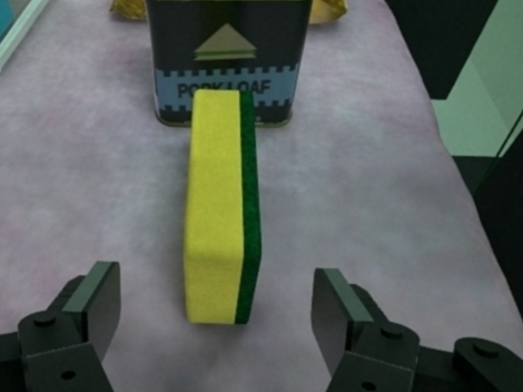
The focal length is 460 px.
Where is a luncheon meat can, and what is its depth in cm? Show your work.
Position in the image: (239, 47)
Opposite edges: (150, 39), (305, 39)
Span in the image = 305 - 150 = 155 px
Physical span ≈ 8.6 cm
Depth = focal length × physical span / span in the image = 460 × 8.6 / 155 = 25.5 cm
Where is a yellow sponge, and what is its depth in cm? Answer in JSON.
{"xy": [209, 208], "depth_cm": 17.7}
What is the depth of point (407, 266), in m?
0.236
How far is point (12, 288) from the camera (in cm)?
22.8
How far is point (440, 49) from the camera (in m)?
0.748
